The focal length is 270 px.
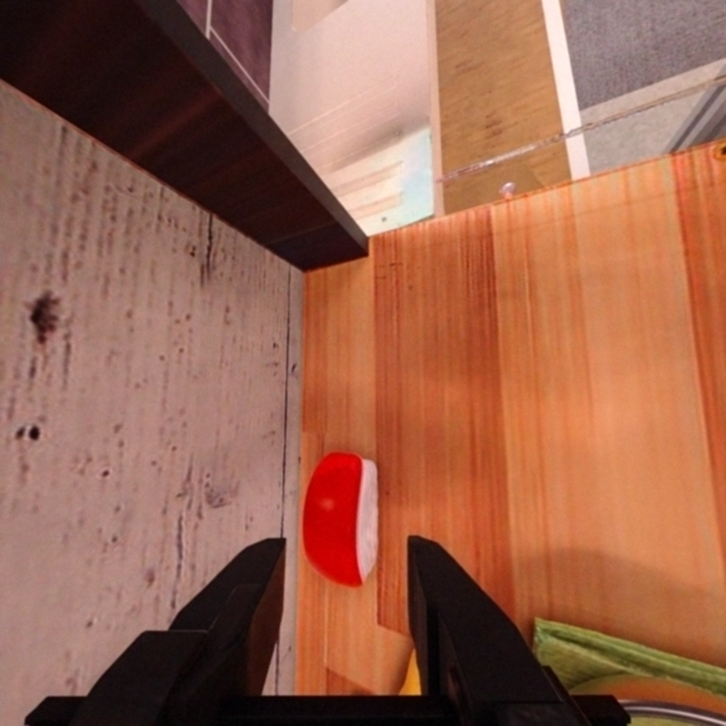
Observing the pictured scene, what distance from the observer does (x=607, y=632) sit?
0.305ft

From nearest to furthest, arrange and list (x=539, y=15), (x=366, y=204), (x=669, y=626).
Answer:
(x=669, y=626)
(x=366, y=204)
(x=539, y=15)

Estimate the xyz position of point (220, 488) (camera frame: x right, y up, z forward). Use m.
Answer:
(-0.060, -0.053, 0.111)

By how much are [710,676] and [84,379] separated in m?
0.199

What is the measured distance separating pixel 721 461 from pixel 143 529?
0.188 meters

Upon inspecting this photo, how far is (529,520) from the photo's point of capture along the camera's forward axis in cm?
10.6

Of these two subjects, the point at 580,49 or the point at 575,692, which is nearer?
the point at 575,692

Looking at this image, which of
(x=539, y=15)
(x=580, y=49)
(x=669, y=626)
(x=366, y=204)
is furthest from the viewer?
(x=580, y=49)

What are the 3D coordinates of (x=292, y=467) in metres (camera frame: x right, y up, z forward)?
(-0.040, -0.060, 0.151)

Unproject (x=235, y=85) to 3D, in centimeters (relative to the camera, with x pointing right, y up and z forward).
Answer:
(-3.5, 7.6, 7.2)

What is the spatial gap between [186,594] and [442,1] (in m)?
0.515

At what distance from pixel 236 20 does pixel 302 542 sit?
13.11 inches

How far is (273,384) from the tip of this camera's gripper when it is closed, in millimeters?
90

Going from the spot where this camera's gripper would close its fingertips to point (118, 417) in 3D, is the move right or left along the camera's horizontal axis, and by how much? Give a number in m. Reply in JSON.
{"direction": "left", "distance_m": 0.070}

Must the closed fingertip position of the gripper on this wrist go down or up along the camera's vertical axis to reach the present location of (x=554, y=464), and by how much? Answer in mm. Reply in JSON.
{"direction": "up", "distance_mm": 27}

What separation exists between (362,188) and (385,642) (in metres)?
0.238

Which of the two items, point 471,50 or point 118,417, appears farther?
point 471,50

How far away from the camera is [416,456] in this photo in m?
0.128

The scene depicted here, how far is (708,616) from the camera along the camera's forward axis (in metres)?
0.083

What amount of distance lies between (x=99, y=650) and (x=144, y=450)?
0.055m

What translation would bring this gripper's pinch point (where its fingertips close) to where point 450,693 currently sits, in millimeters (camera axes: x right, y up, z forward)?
(20, 11, -39)

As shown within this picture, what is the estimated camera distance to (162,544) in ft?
0.299

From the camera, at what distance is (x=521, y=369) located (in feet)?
0.367

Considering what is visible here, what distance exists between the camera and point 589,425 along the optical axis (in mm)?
100

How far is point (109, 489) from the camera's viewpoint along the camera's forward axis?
0.260 ft

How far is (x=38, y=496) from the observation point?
0.220 ft

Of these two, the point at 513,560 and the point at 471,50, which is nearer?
the point at 513,560
